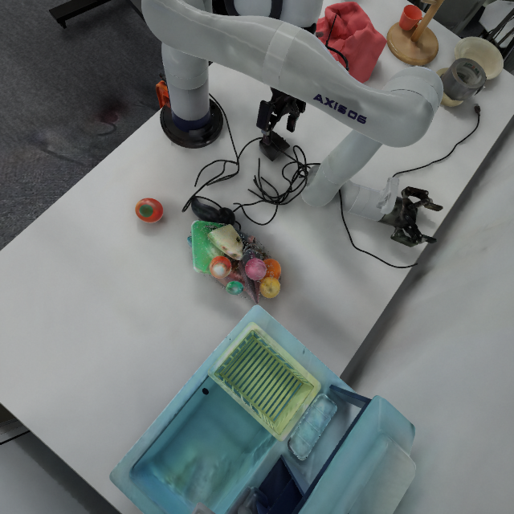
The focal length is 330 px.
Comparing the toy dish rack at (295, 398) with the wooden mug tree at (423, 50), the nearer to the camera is the toy dish rack.
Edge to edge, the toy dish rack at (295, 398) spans 129 millimetres.
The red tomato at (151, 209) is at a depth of 738 millimetres.
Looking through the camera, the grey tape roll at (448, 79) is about 919 millimetres away.
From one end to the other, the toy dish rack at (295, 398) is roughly 185 millimetres.
